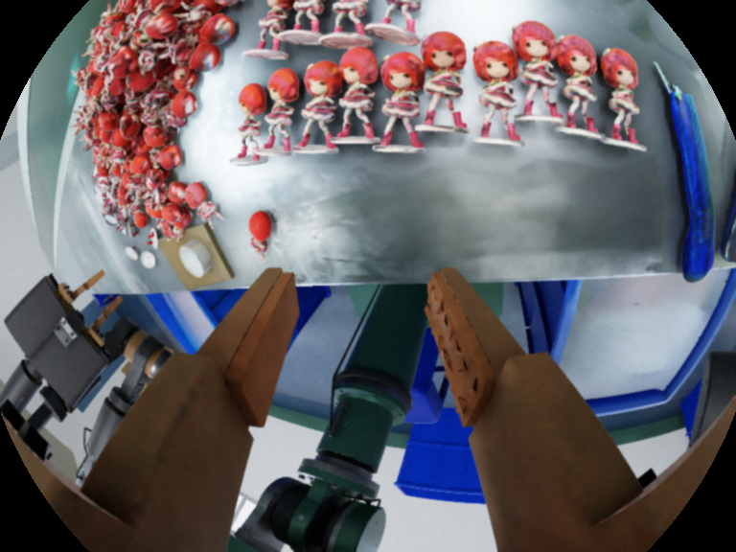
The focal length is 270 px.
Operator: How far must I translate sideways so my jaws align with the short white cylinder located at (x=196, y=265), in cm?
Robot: left by 15.9
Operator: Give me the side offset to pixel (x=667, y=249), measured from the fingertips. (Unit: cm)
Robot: right by 19.8
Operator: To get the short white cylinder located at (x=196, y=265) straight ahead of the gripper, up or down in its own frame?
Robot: down
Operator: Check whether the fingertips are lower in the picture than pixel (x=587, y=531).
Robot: no
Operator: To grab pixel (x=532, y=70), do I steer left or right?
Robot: right
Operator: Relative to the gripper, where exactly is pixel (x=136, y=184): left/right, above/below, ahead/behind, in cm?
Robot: left by 18.8, up by 3.1 and forward by 12.0
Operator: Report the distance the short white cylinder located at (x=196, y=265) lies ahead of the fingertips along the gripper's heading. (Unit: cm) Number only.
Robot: 14.9
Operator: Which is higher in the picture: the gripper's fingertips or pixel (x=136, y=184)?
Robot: pixel (x=136, y=184)
